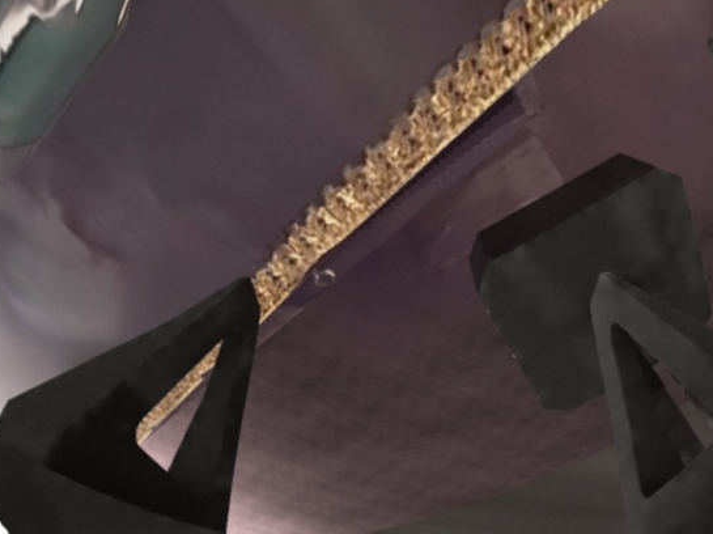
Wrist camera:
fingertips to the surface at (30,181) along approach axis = 4 in
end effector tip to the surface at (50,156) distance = 10 in
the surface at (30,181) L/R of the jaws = Left
